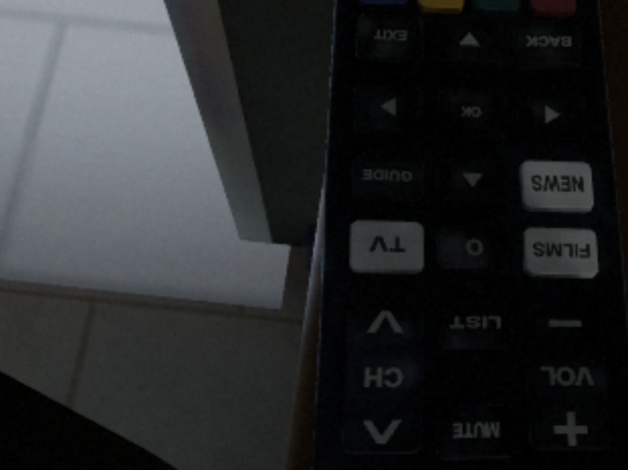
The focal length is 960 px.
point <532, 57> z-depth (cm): 14.3
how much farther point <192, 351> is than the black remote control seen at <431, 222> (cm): 92.3
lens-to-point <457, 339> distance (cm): 12.9
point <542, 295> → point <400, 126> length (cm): 3.2
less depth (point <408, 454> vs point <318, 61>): point <408, 454>
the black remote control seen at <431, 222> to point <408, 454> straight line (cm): 3.2
